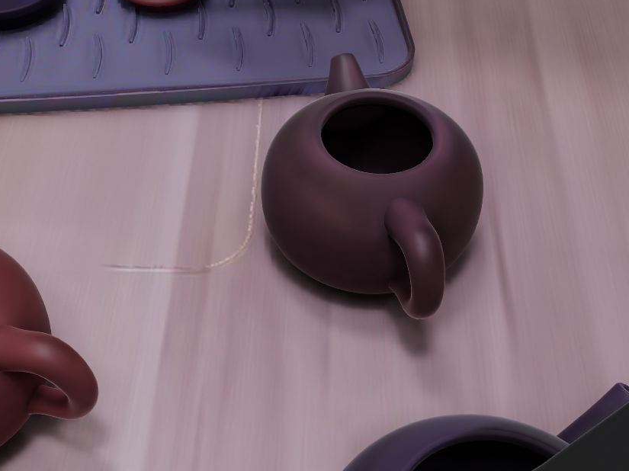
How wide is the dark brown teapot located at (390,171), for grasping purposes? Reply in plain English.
I'd put it at 7.8 cm.
